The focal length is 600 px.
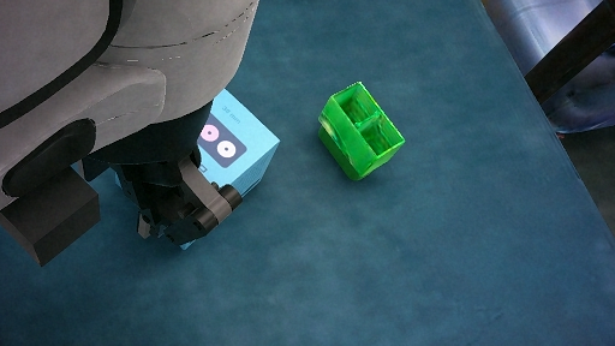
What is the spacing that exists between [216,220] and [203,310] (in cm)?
17.4

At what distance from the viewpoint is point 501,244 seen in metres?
0.523

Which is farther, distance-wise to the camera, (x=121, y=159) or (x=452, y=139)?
(x=452, y=139)

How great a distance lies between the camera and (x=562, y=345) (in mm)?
498

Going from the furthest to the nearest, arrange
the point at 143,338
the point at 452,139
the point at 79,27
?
the point at 452,139
the point at 143,338
the point at 79,27

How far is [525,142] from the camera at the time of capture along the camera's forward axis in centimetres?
57.8

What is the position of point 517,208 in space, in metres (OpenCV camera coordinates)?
(0.189, 0.032, 0.543)

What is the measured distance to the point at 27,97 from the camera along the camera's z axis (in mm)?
120

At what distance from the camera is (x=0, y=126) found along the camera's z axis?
0.391 ft

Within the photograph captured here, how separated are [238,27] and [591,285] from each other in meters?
0.460

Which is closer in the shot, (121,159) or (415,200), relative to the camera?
(121,159)

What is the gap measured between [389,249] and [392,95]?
0.150 m

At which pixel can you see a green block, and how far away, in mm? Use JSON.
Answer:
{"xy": [369, 136], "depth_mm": 505}

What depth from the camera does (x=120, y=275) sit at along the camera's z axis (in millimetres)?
428

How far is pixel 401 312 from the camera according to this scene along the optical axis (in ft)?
1.550

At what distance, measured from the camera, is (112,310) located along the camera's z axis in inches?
16.40

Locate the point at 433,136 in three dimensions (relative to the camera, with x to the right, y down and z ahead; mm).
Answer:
(115, -33, 551)

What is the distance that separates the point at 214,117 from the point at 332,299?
0.165 m
